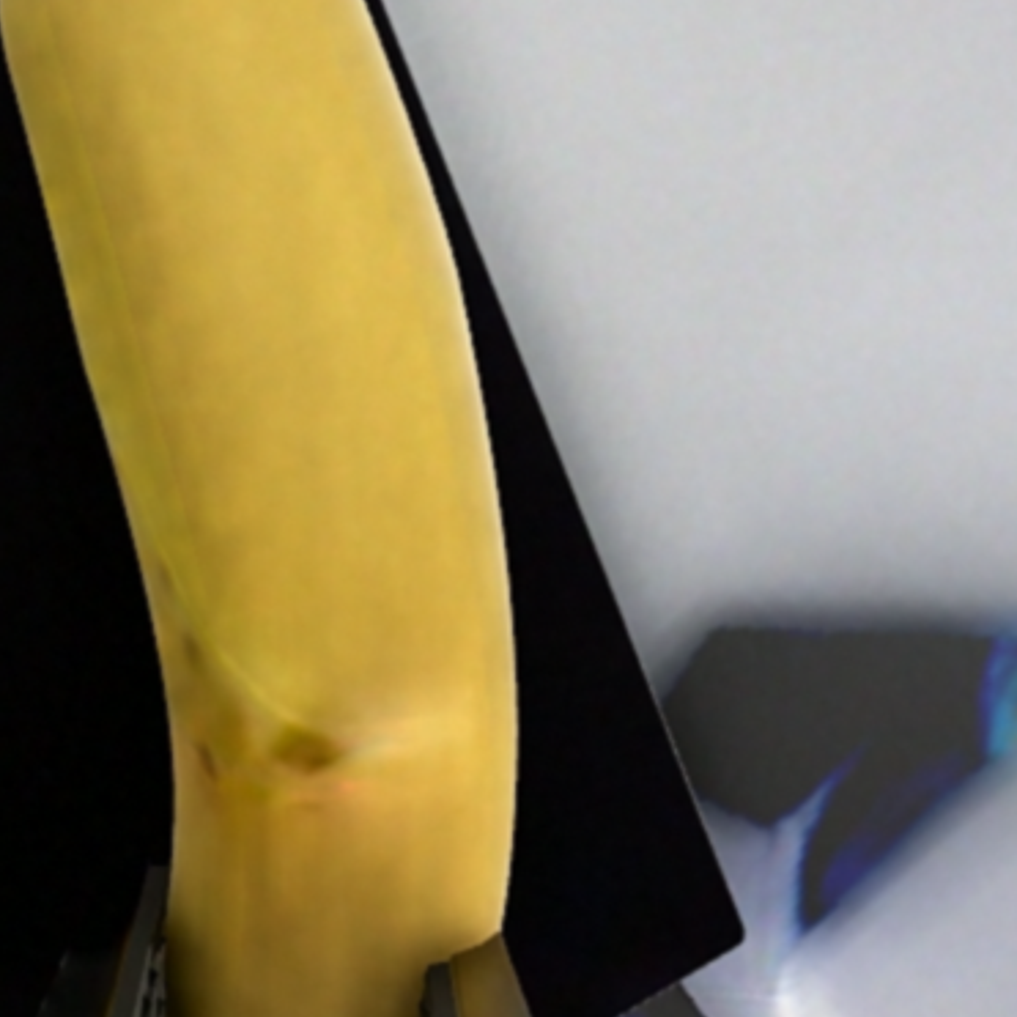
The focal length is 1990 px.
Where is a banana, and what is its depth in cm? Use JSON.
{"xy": [176, 39], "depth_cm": 14.5}
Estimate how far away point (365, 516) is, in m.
0.159
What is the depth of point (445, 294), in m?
0.160
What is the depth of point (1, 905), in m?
0.254
